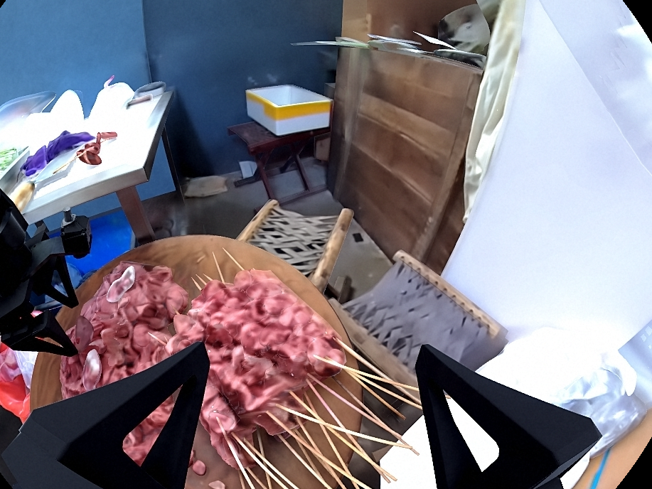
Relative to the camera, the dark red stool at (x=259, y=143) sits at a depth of 89 centimetres.
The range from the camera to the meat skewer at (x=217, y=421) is 19 centimetres.
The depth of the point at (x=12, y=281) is 11 centimetres.
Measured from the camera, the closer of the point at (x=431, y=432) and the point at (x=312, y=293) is the point at (x=431, y=432).
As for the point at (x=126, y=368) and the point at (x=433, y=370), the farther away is the point at (x=126, y=368).
